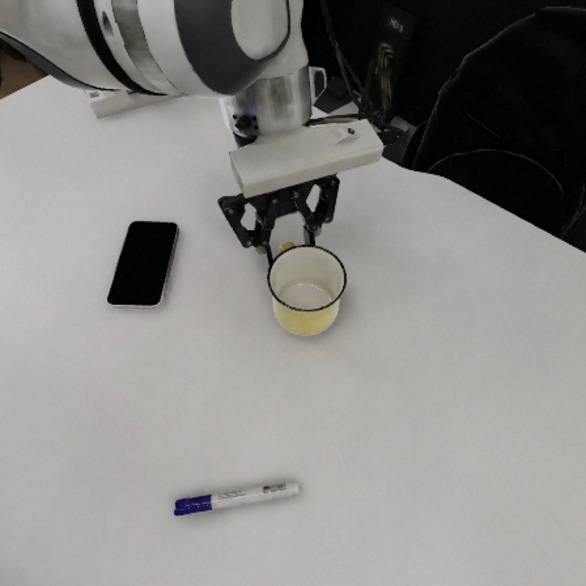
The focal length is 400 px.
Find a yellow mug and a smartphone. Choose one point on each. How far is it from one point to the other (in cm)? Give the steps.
Yellow mug: at (302, 294), depth: about 56.0 cm
Smartphone: at (147, 242), depth: about 58.2 cm
Gap in the image plane: about 24.2 cm
Depth gap = 58.2 - 56.0 = 2.2 cm
Distance = sqrt(gap in the image plane^2 + depth gap^2) = sqrt(24.2^2 + 2.2^2) = 24.3 cm
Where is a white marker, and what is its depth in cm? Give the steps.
Location: (291, 487)
Opposite edges: (210, 502), (298, 487)
Size in the image = sqrt((298 - 210)^2 + (502 - 487)^2) = 89 px
Physical size: about 9.3 cm
Depth = focal length * physical size / size in the image = 400 * 9.3 / 89 = 41.8 cm
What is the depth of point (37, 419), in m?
0.465
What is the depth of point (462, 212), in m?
0.668
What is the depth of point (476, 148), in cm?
70.8
